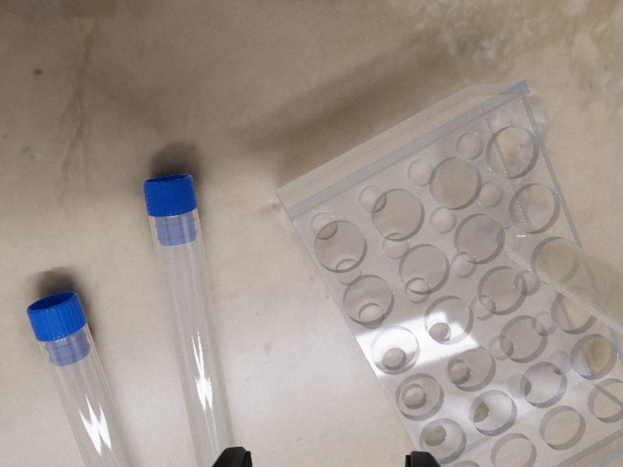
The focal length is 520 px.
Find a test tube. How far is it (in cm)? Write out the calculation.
Position in the image: (188, 259)
Edges: (173, 342), (217, 335)
Apparent size = sqrt((217 - 173)**2 + (342 - 335)**2) = 45 px
True size ~ 1.4 cm
Distance = focal length * true size / apparent size = 520 * 1.4 / 45 = 16.2 cm
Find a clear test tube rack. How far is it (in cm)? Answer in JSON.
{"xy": [429, 191], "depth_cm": 15.0}
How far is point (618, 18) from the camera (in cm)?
18.1
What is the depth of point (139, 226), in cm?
17.3
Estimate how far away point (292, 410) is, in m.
0.197
